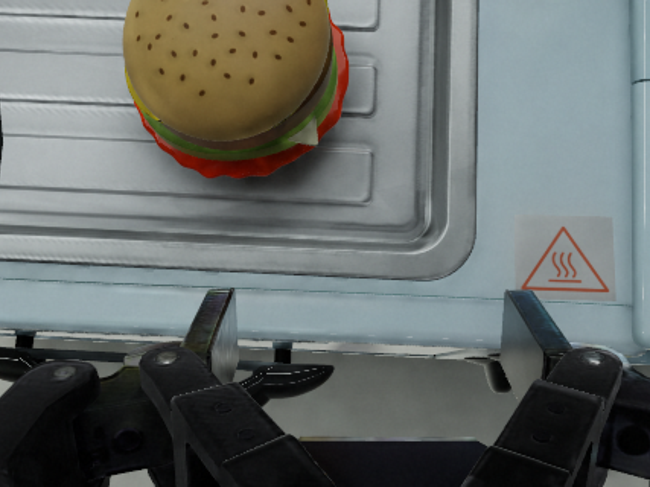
Where along the depth axis is the point at <624, 19>, counting from the camera?

265 mm.

Where along the depth axis is the point at <3, 206>, counting from the camera?

265 mm.

Where along the depth axis is the point at <646, 268>, counting from the camera?

244 mm.

Where along the depth axis is the point at <370, 14>, counting from the camera?

275 mm.

